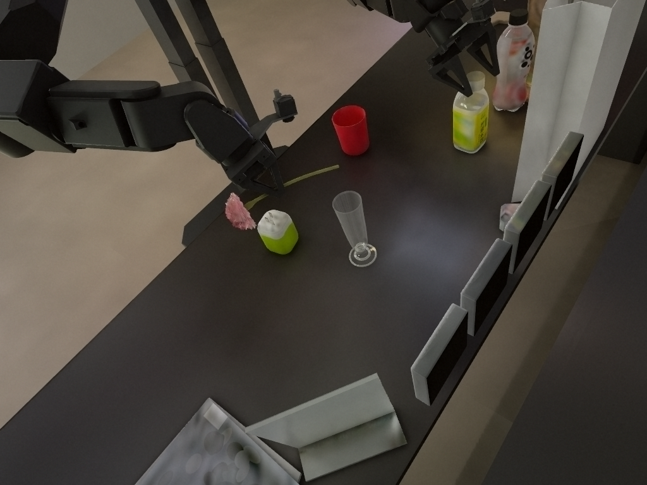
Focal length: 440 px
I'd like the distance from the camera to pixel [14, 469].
Somewhere near 28.4 inches.
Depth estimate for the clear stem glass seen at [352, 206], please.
Somewhere near 29.0 inches.
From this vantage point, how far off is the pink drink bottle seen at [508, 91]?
Estimated at 35.7 inches.
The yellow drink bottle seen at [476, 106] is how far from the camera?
About 31.9 inches from the camera.
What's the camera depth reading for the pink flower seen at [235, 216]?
Its depth is about 25.3 inches.
